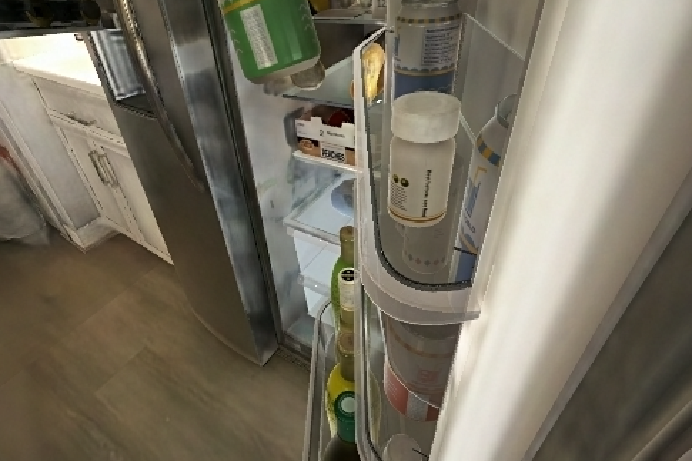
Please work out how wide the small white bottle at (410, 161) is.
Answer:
4.2 cm
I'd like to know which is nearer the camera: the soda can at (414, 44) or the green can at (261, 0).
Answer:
the green can
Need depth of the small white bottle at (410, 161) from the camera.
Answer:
26.1 cm
